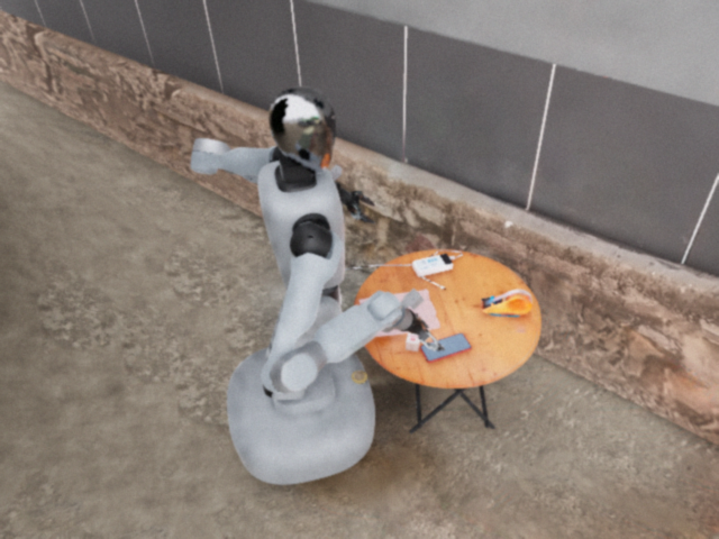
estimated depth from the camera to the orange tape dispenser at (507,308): 2.14 meters
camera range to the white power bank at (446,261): 2.35 meters
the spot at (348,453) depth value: 2.20 meters
